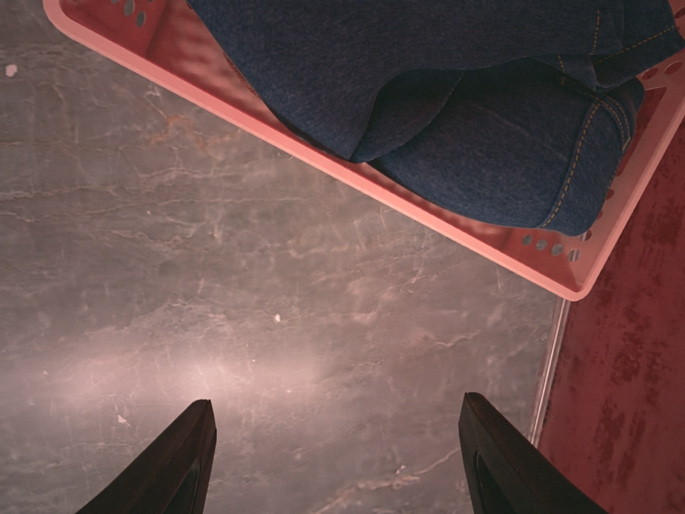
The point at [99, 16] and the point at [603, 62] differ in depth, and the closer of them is the point at [99, 16].
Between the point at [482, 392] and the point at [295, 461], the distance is 19 cm.
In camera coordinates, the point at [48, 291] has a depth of 25 cm.
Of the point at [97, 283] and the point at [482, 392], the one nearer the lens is the point at [97, 283].
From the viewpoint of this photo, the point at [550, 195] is 23 cm away.
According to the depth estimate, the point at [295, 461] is 32 cm from the camera.
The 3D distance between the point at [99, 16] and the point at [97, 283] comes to 17 cm.
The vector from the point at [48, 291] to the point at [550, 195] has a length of 34 cm.
